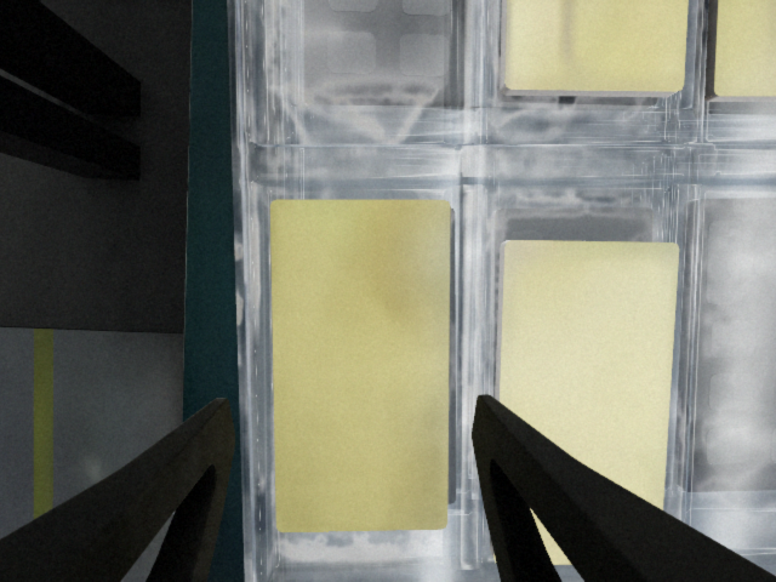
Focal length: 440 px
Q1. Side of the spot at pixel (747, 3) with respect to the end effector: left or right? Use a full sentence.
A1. With the gripper as reference, the spot at pixel (747, 3) sits to the right.

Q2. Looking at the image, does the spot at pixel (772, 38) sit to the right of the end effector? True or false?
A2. true

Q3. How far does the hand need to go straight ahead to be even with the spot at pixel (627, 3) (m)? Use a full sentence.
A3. Measured along the approach axis, the fingertips are short of the spot at pixel (627, 3) by 0.07 m.

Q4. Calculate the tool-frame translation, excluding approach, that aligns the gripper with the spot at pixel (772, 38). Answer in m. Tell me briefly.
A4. Go 0.13 m right and 0.08 m up.

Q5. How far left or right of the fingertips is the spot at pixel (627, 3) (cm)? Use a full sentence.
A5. The left/right displacement of the spot at pixel (627, 3) relative to the tool tip is 8 cm right.

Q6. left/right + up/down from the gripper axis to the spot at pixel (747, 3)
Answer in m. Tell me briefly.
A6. Move 0.12 m right and 0.09 m up.

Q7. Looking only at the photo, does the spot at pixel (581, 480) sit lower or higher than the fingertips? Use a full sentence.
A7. The spot at pixel (581, 480) is lower in the photo.

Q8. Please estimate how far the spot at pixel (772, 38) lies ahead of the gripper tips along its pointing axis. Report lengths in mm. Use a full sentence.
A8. Only counting the approach direction, the spot at pixel (772, 38) is forward of the fingertip plane by 65 mm.

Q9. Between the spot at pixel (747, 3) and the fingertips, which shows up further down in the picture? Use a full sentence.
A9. The fingertips are further down in the picture.

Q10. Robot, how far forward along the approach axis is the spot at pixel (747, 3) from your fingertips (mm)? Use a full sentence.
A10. Counting only the direction the gripper points, the spot at pixel (747, 3) is ahead of the jaw tips by 69 mm.

